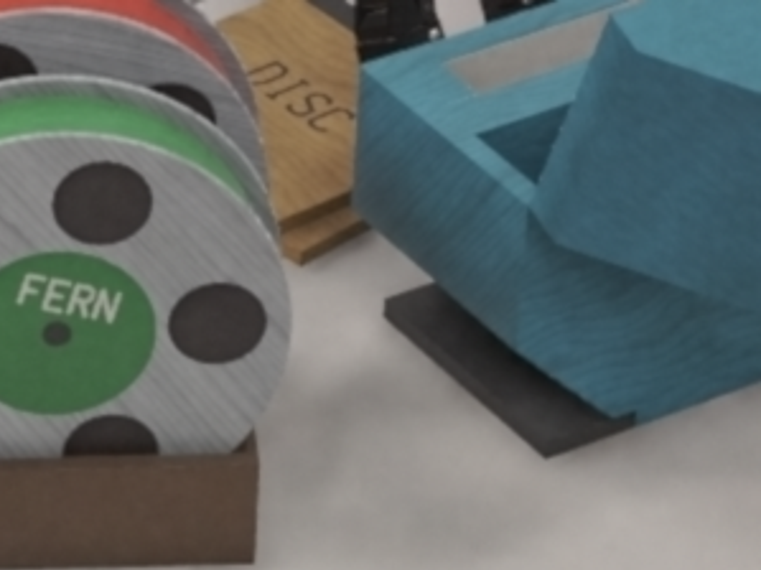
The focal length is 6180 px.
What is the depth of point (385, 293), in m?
2.427
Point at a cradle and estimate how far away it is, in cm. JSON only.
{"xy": [204, 505], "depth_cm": 226.7}
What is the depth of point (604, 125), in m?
2.194
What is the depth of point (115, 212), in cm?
219.7
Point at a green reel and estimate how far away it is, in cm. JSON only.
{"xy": [57, 253], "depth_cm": 220.6}
